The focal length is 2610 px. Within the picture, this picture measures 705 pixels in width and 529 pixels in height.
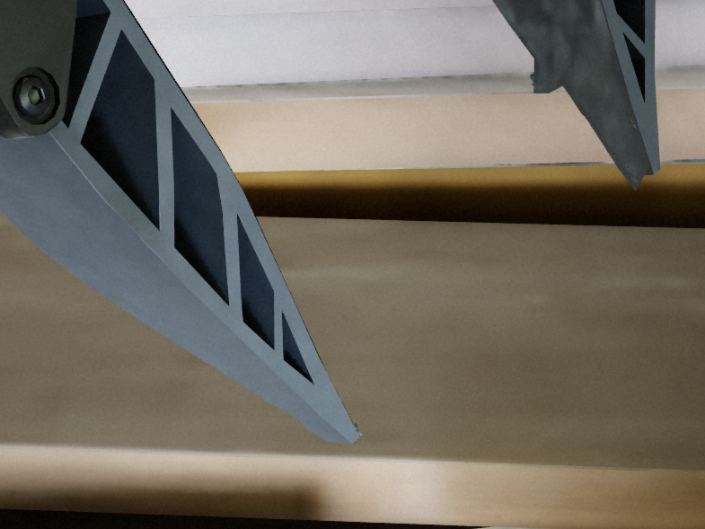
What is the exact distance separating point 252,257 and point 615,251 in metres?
0.189

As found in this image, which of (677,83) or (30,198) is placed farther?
(677,83)

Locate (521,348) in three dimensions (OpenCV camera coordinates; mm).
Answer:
(30, 15, 461)

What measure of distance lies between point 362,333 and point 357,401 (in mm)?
16

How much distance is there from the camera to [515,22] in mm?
343

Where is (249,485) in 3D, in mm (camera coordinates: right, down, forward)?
(-18, 38, 451)

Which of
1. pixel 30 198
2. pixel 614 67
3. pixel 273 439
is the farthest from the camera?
pixel 273 439

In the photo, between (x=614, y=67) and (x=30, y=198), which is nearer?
(x=30, y=198)

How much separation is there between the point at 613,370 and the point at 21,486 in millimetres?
106

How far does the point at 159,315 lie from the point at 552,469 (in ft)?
0.501

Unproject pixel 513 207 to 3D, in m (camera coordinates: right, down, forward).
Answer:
(0.031, -0.011, 0.500)

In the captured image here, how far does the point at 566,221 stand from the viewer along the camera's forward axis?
1.649ft

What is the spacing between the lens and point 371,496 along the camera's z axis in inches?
17.75

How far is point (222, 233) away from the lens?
29.3 cm

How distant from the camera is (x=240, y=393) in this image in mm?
456

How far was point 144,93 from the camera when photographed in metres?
0.288

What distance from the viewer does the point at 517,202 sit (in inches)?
19.66

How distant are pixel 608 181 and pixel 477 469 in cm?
7.7

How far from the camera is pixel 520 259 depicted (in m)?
0.477

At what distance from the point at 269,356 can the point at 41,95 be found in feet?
0.156

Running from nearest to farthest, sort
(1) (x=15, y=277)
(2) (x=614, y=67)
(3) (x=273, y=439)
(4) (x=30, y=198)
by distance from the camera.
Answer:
(4) (x=30, y=198) < (2) (x=614, y=67) < (3) (x=273, y=439) < (1) (x=15, y=277)

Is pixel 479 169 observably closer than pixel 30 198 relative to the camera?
No

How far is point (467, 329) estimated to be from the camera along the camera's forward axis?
465 mm
